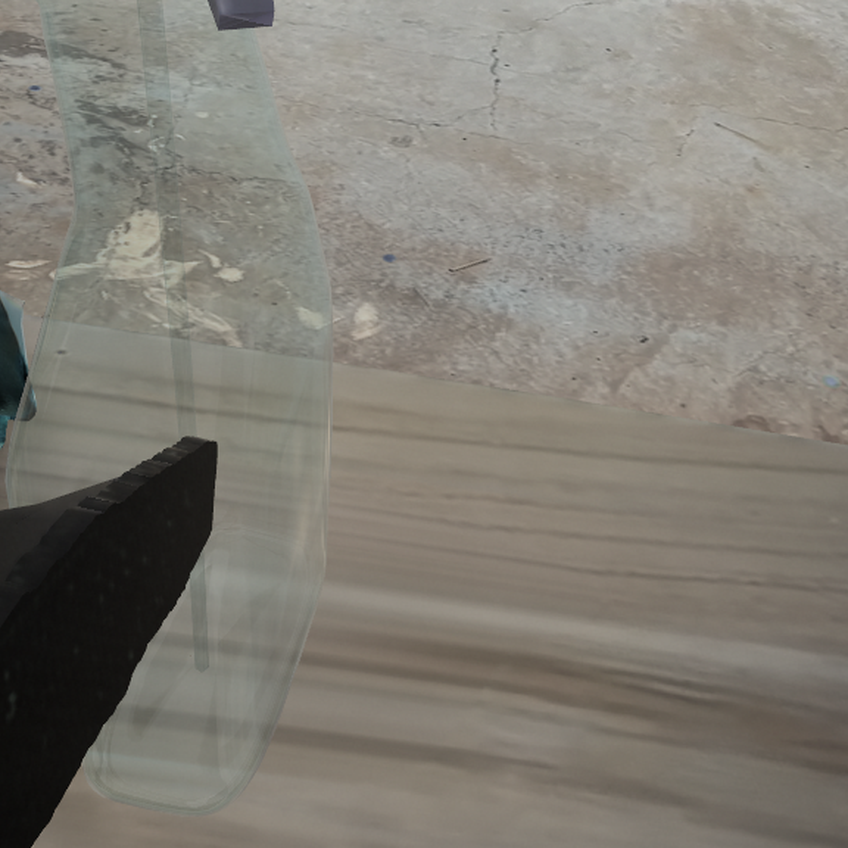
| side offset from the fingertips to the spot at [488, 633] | left: 2.7 cm |
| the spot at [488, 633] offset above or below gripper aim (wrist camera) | down: 11.9 cm |
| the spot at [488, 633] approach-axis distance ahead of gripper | 14.3 cm |
